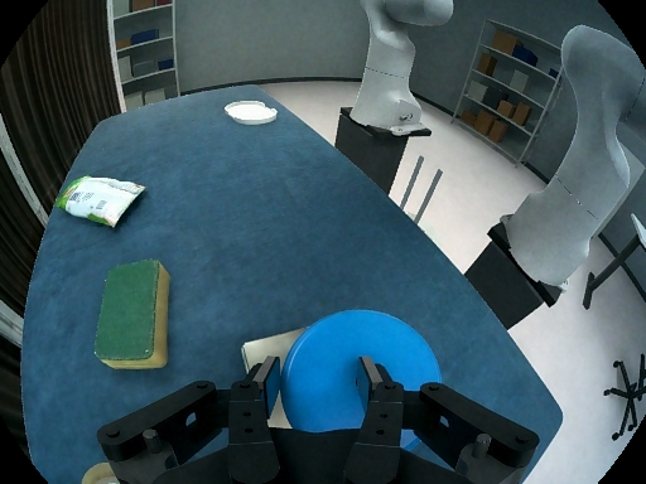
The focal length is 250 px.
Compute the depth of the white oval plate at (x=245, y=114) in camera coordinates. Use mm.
~561 millimetres
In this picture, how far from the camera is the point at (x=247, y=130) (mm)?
~501 millimetres
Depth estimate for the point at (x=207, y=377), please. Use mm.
~185 millimetres
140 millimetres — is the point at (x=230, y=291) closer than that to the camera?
No
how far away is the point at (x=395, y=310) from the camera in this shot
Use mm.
~256 millimetres
